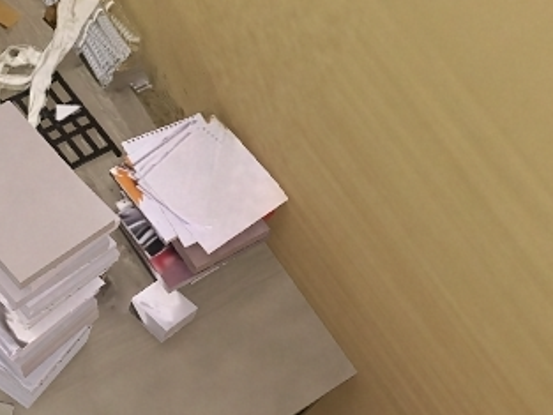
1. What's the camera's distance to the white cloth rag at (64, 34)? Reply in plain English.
The range from the camera to the white cloth rag at (64, 34) is 1.64 m.
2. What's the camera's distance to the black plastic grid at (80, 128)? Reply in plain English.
The range from the camera to the black plastic grid at (80, 128) is 1.63 m.
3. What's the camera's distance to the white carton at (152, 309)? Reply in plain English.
The range from the camera to the white carton at (152, 309) is 1.45 m.
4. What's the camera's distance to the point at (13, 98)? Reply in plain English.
The range from the camera to the point at (13, 98) is 1.62 m.
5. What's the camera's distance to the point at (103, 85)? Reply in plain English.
The range from the camera to the point at (103, 85) is 1.66 m.
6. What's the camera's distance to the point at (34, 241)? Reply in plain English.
The range from the camera to the point at (34, 241) is 1.06 m.
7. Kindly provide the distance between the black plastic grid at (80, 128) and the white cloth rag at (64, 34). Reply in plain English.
The real-world distance between the black plastic grid at (80, 128) and the white cloth rag at (64, 34) is approximately 0.16 m.
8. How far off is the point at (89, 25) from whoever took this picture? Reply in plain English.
The estimated depth of the point at (89, 25) from the camera is 1.64 m.
